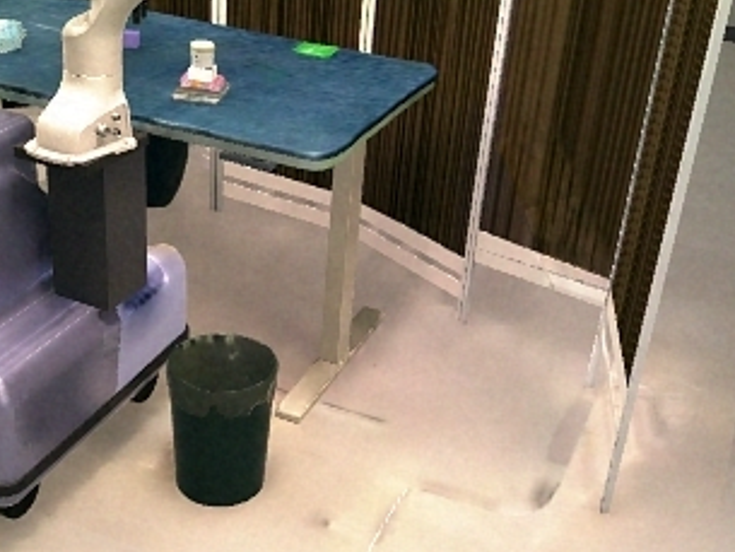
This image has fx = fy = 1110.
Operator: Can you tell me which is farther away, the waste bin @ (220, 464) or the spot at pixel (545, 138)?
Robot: spot at pixel (545, 138)
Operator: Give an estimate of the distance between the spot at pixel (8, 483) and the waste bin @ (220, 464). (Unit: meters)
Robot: 0.43
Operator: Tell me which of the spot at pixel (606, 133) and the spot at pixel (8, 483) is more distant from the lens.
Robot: spot at pixel (606, 133)
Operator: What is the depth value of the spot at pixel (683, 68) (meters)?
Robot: 2.24
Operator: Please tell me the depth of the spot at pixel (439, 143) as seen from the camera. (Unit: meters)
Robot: 3.09
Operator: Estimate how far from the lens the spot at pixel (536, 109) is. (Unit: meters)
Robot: 2.79
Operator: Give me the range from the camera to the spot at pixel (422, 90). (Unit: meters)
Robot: 2.75
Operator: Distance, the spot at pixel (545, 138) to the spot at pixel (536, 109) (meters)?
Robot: 0.08
